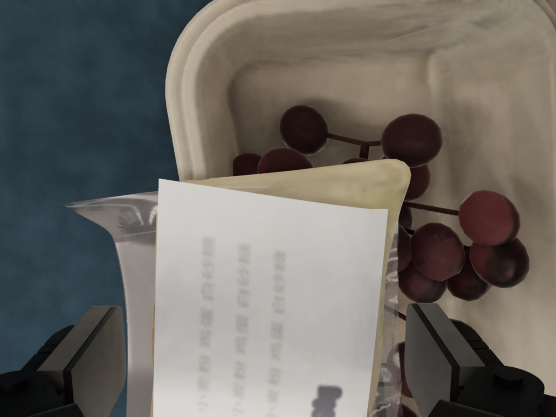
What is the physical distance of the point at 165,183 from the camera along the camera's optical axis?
5.48 inches

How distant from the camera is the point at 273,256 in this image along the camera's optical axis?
0.461 feet

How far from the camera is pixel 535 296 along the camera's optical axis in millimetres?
206

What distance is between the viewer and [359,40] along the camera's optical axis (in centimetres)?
20.4

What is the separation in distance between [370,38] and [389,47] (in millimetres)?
19

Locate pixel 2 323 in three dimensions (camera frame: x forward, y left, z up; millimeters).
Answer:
(234, 111, -46)

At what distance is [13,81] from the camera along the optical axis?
0.215m

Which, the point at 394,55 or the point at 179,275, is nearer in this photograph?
the point at 179,275

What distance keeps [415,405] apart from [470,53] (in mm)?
146

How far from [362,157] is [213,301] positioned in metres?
0.083

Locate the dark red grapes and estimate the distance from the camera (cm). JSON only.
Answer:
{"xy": [435, 250], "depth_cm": 18.5}

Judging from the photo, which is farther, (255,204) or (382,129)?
(382,129)

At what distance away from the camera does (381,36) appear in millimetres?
202

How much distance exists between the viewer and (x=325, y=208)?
141 mm

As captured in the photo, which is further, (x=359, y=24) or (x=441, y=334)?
(x=359, y=24)

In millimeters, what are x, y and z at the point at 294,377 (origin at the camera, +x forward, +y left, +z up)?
(144, -4, -42)

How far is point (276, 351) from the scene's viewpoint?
143 millimetres

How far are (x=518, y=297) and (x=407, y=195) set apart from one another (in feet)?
0.200
